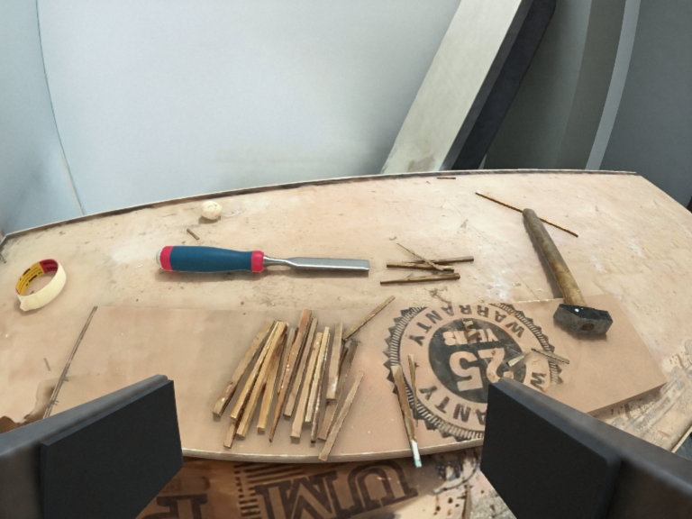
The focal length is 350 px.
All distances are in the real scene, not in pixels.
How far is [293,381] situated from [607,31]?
157.9 centimetres

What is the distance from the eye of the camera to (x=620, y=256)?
19.55 inches

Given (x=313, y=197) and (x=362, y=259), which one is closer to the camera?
(x=362, y=259)

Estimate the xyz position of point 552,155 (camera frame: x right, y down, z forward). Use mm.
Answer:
(847, -426, 1202)

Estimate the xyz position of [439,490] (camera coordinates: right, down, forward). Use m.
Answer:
(0.075, 0.186, 0.229)

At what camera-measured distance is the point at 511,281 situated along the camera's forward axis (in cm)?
43.4

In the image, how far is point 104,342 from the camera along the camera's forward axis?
0.299 m

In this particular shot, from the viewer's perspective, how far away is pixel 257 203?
56.4 centimetres

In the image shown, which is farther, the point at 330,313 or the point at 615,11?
the point at 615,11

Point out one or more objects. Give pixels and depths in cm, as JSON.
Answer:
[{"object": "thin wooden stick", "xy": [302, 326], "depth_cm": 33.2}, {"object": "masking tape roll", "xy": [46, 295], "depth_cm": 34.7}, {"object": "flat wooden board", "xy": [607, 380], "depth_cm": 28.3}, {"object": "wooden handled hammer", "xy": [582, 315], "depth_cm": 32.7}]

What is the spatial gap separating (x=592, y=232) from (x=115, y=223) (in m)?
0.878

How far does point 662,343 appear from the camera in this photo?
1.104 ft

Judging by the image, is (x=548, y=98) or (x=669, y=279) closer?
(x=669, y=279)

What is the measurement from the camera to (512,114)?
1350 millimetres

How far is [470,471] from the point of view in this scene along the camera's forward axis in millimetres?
241

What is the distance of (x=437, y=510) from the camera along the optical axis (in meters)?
0.216

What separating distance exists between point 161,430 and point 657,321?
1.975 ft

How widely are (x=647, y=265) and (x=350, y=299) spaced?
571 millimetres
